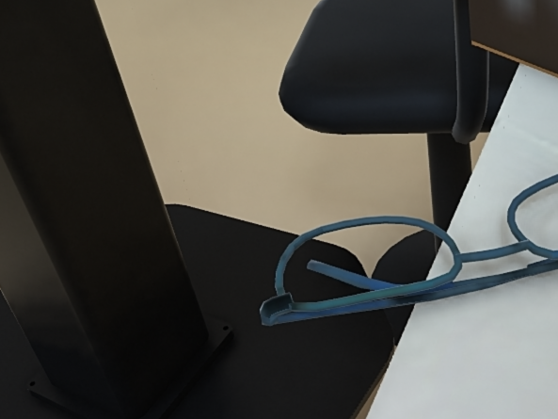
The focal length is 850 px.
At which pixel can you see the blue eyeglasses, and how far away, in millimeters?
(436, 290), 266 millimeters

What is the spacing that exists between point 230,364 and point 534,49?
634 millimetres

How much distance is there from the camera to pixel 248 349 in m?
0.93

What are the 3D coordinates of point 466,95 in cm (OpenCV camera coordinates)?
(17.2, -10.5, 80.1)

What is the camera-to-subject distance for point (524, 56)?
358 mm

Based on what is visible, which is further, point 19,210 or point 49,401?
point 49,401

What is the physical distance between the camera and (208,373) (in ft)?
3.00

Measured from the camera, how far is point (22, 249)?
0.75m

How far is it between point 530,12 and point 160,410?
64.0 centimetres

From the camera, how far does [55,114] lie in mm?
682

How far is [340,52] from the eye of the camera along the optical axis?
1017mm

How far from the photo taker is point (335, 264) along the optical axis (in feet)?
3.33

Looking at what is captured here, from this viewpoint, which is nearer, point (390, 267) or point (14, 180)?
point (14, 180)

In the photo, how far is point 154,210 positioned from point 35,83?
0.20 metres

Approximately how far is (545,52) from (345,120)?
0.61m

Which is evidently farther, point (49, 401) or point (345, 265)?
point (345, 265)

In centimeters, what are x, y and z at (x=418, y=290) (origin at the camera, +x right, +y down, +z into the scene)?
(4.0, 2.4, 25.0)

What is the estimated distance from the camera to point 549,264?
10.28 inches
